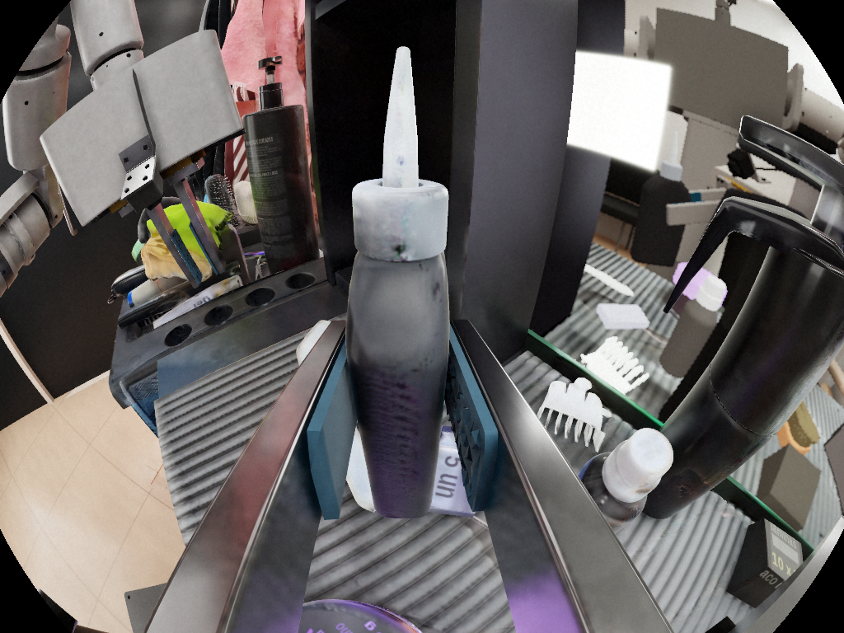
what correction lines the end effector up with the white clipper guard at (575, 396)? horizontal and vertical

12.4 cm right; 8.1 cm down.

Along the approach axis only, how far from the fingertips to the tall black pump bottle at (274, 201)?

30.3 cm.

As viewed from the wrist camera, by how much is the tall black pump bottle at (274, 201) above or below the gripper's line?

7.0 cm up.

what's the side-to-side gap from the fingers to the tall black pump bottle at (274, 201)

15.8 cm left.

